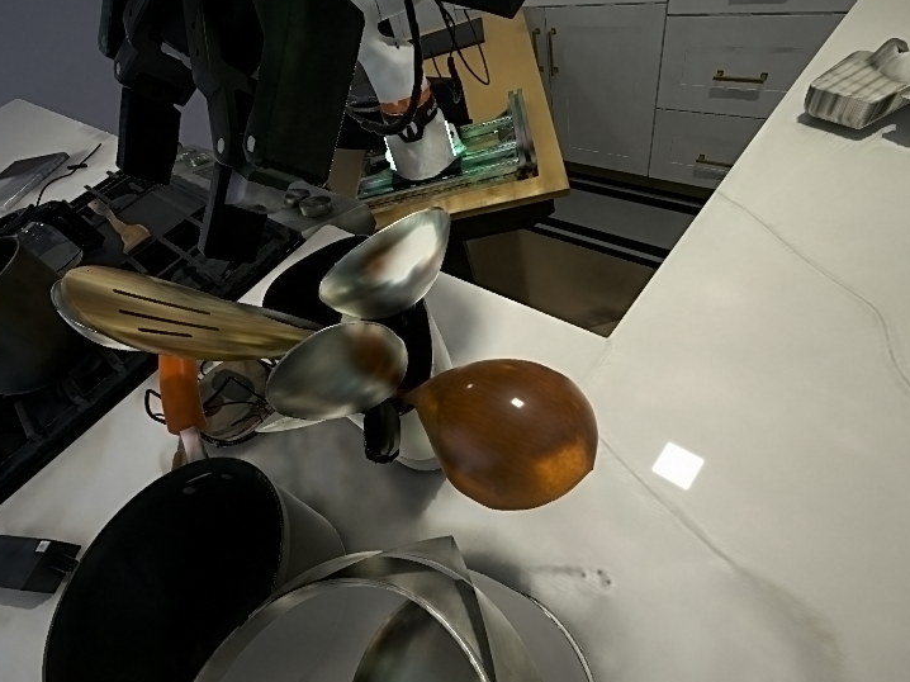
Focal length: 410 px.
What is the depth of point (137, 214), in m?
0.826
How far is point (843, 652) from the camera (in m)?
0.253
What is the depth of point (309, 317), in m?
0.401
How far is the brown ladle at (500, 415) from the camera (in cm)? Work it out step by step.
Real size: about 7.5 cm
Edges: (462, 366), (562, 496)
Apparent size = sqrt((562 - 462)^2 + (496 - 366)^2) = 164 px
Depth = focal length * real size / apparent size = 410 * 7.5 / 164 = 18.8 cm
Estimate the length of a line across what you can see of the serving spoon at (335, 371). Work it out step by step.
Real size: about 7.2 cm
Edges: (265, 389), (408, 353)
Apparent size = sqrt((408 - 265)^2 + (389 - 353)^2) = 147 px
